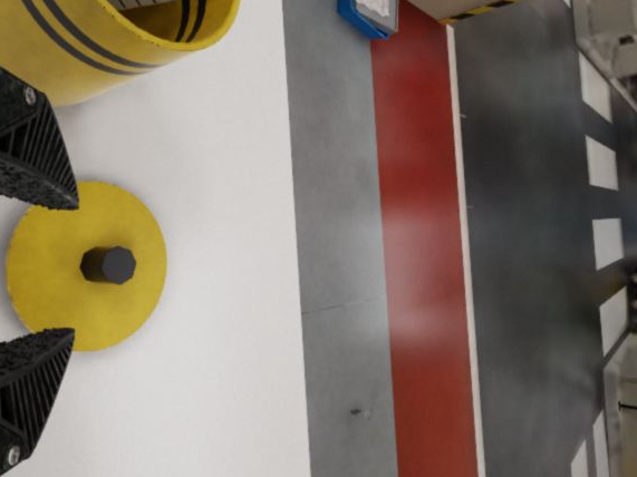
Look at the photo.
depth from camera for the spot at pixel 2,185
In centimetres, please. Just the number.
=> 15.2
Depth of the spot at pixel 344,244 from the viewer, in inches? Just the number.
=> 73.9
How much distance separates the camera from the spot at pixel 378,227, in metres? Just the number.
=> 2.084
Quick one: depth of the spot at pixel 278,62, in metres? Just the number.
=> 0.388
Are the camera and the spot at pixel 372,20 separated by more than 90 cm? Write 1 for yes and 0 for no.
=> 1
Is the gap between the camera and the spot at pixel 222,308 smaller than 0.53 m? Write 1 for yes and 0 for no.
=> 1
